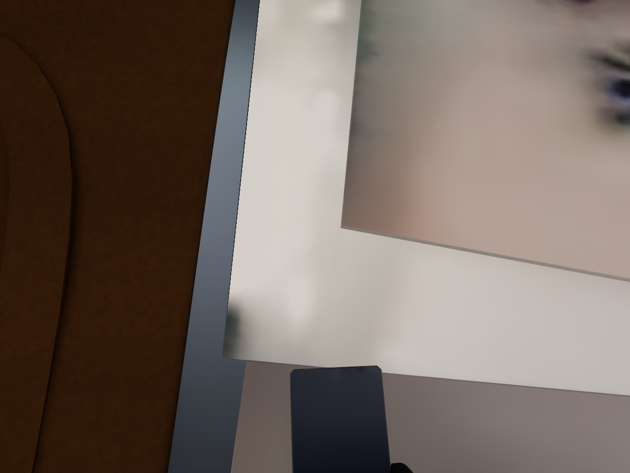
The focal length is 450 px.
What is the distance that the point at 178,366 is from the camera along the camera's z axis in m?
0.158

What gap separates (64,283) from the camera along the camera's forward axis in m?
0.164

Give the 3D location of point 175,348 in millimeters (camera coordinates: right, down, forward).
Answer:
(-49, 39, 159)

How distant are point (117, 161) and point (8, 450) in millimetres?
106

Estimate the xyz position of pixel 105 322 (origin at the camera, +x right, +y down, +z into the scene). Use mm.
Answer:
(-75, 31, 162)

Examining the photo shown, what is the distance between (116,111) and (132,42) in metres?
0.033

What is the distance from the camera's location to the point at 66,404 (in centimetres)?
15.4

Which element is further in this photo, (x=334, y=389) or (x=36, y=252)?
(x=36, y=252)

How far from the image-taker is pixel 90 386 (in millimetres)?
155

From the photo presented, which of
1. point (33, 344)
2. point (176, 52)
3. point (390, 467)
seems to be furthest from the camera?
point (176, 52)

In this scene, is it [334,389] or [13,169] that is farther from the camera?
[13,169]

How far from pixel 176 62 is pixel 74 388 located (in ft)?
0.427

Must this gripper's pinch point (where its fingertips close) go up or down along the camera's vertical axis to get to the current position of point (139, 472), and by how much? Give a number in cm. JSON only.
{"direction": "down", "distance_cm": 1.9}

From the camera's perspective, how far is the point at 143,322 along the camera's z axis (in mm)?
162

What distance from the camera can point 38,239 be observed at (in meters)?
0.168

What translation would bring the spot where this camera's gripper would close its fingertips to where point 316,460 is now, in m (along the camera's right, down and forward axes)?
(-0.006, -0.007, 0.002)

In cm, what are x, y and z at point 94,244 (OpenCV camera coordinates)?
(-8.2, 0.3, 17.0)

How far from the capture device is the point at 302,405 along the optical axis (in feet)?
0.353

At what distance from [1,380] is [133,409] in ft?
0.155

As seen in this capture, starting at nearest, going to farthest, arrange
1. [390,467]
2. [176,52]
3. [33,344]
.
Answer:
[390,467] → [33,344] → [176,52]

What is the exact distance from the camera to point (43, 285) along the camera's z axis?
163 mm

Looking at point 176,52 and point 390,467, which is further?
point 176,52

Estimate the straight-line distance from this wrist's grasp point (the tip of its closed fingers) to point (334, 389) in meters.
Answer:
0.022

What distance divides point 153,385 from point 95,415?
0.068ft

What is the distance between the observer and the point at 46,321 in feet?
0.525

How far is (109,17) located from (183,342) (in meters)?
0.142
